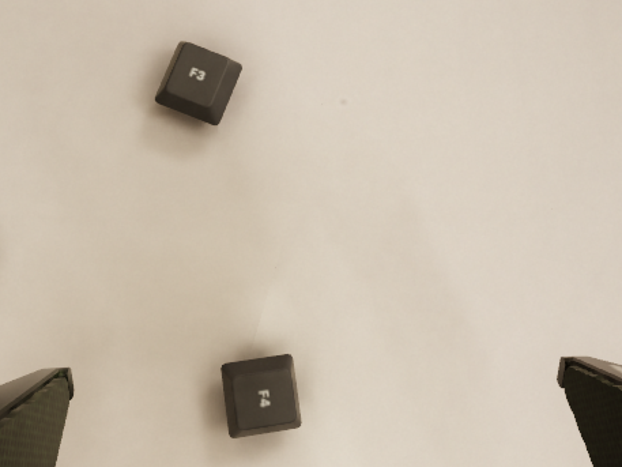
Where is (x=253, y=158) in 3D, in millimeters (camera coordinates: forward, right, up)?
(173, -16, 21)

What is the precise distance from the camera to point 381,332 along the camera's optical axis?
173mm

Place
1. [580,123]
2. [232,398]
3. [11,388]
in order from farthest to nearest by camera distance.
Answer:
[580,123]
[232,398]
[11,388]

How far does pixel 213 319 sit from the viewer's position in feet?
0.553

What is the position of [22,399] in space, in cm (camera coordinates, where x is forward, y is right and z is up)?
(8.9, -4.0, -2.3)

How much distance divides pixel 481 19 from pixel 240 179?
84 mm

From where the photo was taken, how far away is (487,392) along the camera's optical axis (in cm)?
17.4

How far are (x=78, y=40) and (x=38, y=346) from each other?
0.083m

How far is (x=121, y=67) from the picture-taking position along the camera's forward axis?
0.565 ft

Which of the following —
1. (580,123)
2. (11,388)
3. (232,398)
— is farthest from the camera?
(580,123)

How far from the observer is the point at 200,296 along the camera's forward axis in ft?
0.554

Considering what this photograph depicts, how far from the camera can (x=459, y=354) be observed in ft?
0.572

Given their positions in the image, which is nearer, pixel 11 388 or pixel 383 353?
pixel 11 388

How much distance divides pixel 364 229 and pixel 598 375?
0.269ft

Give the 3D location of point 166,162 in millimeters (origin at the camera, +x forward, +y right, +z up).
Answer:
(171, -39, 19)

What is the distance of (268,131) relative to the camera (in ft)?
0.572

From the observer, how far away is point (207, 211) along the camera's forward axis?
0.171 m

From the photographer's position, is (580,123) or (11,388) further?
(580,123)

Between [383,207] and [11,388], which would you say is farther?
[383,207]

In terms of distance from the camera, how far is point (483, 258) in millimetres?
177

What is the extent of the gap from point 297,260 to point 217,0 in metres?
0.076

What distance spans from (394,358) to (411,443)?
22 millimetres

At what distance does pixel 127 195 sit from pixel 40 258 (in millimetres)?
28
